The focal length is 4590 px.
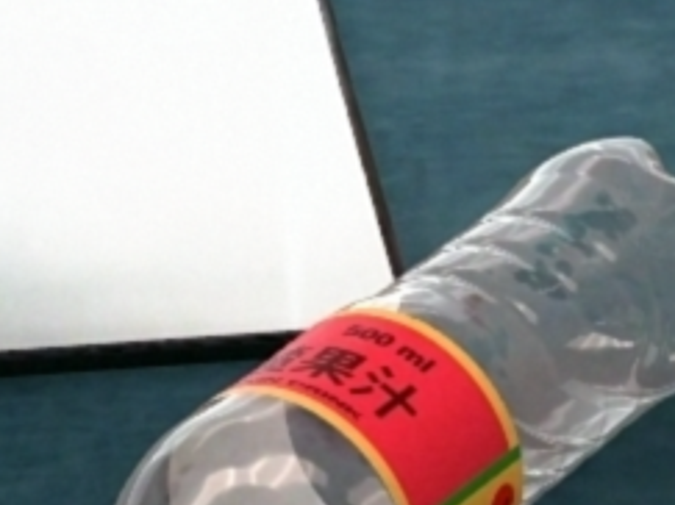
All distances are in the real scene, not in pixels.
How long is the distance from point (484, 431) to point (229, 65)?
272 millimetres

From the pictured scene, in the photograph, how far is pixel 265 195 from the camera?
1150 millimetres

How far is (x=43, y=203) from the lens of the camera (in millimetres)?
1148

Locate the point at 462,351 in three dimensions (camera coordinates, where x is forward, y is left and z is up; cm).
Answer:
(97.2, -2.6, -2.1)

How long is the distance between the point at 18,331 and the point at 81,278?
0.03 meters

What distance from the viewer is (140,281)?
43.76 inches

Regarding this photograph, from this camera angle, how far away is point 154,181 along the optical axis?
1.16m

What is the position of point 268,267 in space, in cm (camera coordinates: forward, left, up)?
(111.7, 1.7, -0.4)

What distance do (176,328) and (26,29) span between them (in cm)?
17.2

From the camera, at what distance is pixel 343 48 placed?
122.3 cm

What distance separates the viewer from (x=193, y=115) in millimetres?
1190

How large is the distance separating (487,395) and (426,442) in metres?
0.02

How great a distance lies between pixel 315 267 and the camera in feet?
3.66

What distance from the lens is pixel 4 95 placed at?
3.942 feet

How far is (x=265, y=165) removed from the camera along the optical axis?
116.5cm

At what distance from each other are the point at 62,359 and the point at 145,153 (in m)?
0.11

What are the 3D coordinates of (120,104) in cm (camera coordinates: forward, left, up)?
(119.7, 5.6, 3.9)
